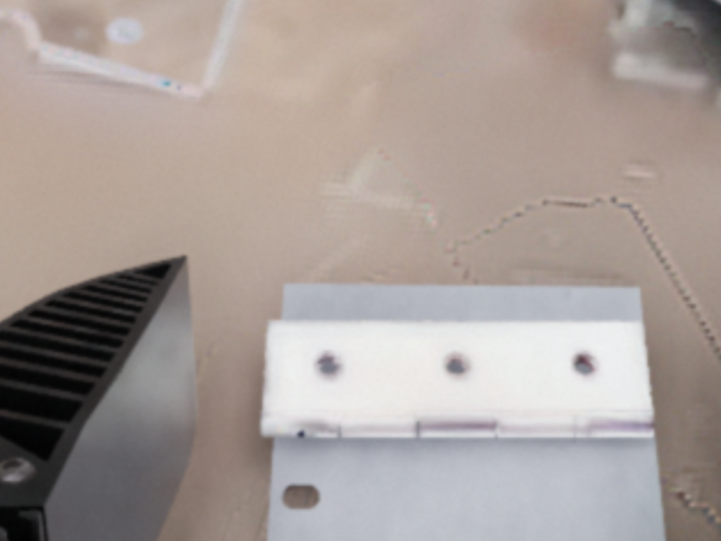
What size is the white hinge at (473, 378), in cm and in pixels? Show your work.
Physical size ≈ 5.8 cm
Edge pixels: (265, 378), (649, 378)
Size in pixels = 649 - 265 = 384 px
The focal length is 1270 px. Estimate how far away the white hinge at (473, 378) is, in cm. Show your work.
Depth = focal length · physical size / size in pixels = 1270 · 5.8 / 384 = 19.2 cm
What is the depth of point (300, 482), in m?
0.186
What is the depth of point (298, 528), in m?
0.182
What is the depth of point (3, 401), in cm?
13.3
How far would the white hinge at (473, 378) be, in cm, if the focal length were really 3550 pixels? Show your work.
Depth = focal length · physical size / size in pixels = 3550 · 5.8 / 384 = 53.6 cm
